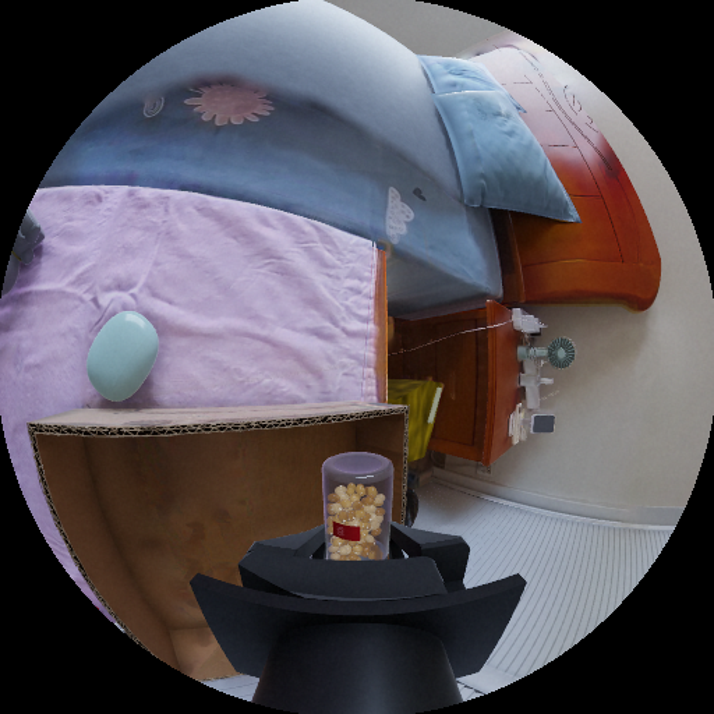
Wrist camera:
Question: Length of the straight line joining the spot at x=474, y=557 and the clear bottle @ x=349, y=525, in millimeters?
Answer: ~812 millimeters

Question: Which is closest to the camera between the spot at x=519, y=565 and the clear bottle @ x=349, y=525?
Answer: the clear bottle @ x=349, y=525

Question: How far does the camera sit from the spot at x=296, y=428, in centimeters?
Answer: Depth: 19.3 centimeters.

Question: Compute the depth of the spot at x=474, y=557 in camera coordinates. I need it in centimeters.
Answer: Close to 55.8 centimeters.

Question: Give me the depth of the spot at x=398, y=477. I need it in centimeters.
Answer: Looks like 18.8 centimeters.

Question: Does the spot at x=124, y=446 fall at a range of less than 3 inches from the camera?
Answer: No

